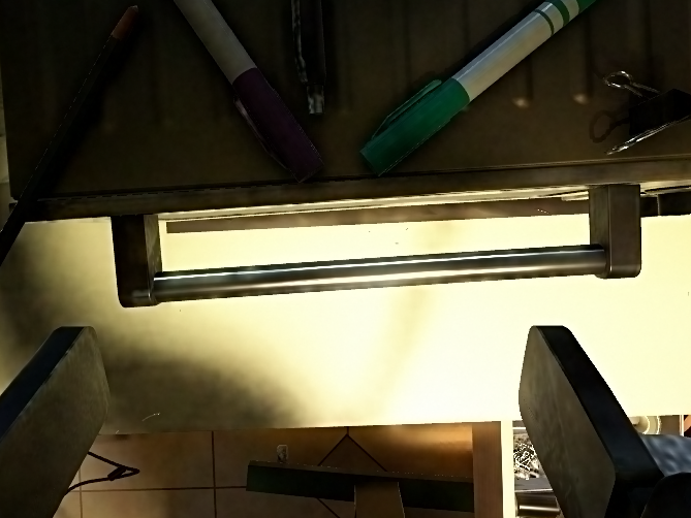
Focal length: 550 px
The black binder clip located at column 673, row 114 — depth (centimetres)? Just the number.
22.8

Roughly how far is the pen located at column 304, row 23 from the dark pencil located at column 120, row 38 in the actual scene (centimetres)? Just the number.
8.5

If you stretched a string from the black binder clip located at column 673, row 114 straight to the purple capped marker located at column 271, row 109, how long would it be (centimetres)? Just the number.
17.0

